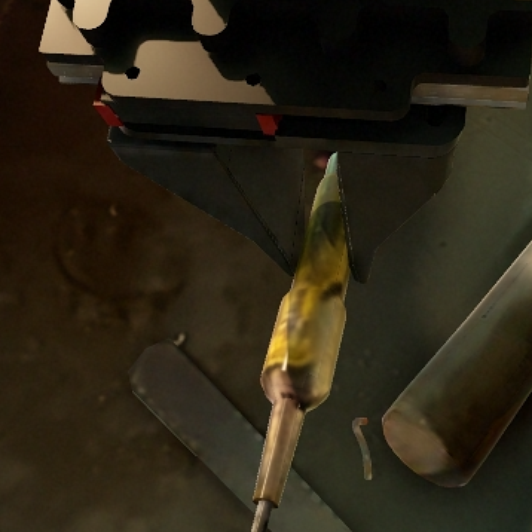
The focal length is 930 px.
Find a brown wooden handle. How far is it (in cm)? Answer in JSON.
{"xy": [531, 308], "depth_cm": 33.0}
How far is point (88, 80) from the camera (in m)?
0.16
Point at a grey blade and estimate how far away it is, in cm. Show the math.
Location: (153, 381)
Endpoints: (186, 445), (230, 402)
Size in pixels = √((230 - 186)² + (445 - 402)²) = 62 px
Real size ≈ 2.2 cm
Depth = focal length · real size / size in pixels = 930 · 2.2 / 62 = 33.0 cm
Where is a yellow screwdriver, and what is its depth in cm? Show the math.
Location: (305, 376)
Endpoints: (272, 337), (338, 353)
Size in pixels = √((338 - 272)² + (353 - 337)²) = 68 px
Real size ≈ 1.6 cm
Depth = focal length · real size / size in pixels = 930 · 1.6 / 68 = 21.9 cm
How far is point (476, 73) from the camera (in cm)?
14.3
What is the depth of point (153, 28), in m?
0.15
